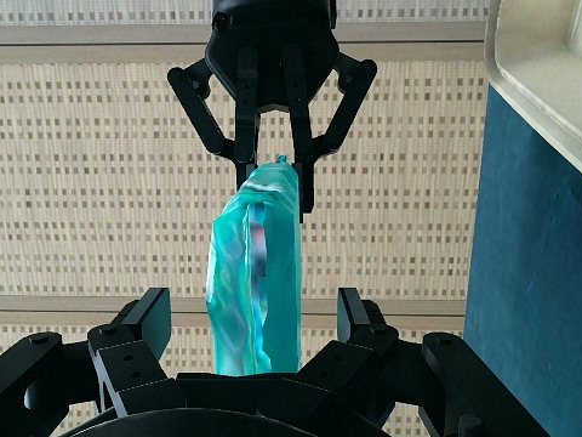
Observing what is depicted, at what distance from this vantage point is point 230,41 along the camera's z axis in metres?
0.31

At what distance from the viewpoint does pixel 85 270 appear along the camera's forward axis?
0.94 meters

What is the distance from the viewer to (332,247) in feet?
2.99

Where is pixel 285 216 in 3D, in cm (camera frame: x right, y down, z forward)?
(-0.2, -0.1, 17.6)

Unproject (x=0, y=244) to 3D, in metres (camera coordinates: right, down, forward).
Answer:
(-0.541, 0.049, 0.936)

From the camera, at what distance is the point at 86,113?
2.863 ft

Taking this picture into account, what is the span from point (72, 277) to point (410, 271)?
63.0cm

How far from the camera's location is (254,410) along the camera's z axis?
0.12 m

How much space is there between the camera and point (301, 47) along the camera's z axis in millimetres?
309

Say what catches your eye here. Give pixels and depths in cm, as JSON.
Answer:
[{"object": "teal wet wipes pack", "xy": [267, 216], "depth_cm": 17.1}]

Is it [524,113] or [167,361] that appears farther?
[167,361]

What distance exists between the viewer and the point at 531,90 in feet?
0.88

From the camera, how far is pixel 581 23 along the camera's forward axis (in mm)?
298

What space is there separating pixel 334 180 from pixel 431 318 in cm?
31.6

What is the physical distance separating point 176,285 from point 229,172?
238mm

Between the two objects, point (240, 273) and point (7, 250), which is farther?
point (7, 250)

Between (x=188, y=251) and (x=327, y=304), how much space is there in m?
0.28

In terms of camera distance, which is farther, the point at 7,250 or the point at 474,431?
the point at 7,250
